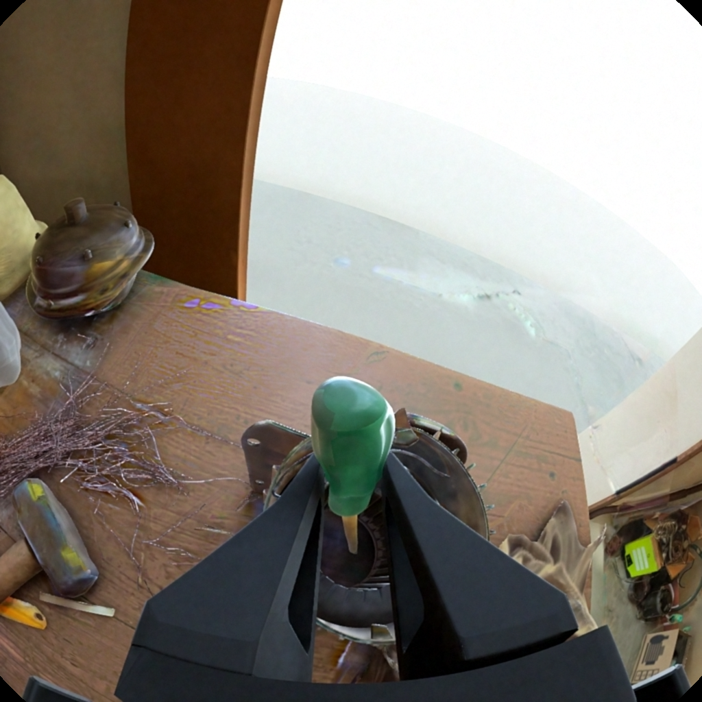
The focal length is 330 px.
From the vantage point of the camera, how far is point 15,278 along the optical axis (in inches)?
11.34

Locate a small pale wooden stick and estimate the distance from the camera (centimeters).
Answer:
(98, 608), 14.9 centimeters

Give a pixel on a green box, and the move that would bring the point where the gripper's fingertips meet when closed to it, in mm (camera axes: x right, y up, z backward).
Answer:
[631, 563], offset (1311, -958, -803)

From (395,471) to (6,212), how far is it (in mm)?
578

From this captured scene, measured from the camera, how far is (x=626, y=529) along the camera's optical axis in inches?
40.08

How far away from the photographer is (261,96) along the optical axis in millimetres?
411

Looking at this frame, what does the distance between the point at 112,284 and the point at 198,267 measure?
37.9 centimetres

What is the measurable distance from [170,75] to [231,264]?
1.342ft

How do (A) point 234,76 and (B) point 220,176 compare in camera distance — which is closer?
(A) point 234,76

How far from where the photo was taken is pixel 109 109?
1.465ft

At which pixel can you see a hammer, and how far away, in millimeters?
(62, 560), 139 millimeters

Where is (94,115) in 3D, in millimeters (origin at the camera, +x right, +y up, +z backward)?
(-595, 546, -456)

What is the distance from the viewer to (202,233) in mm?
601

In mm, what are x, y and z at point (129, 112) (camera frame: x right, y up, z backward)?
(-428, 462, -416)

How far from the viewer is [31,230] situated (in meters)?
0.316

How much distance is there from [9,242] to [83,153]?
474mm

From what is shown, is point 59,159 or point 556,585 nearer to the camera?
point 556,585

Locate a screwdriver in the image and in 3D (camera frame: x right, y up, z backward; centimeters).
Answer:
(362, 433), at (0.2, -1.6, -6.3)

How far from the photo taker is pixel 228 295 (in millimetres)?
711

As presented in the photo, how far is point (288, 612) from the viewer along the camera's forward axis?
70 mm

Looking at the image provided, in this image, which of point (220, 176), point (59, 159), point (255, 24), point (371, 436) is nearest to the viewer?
point (371, 436)
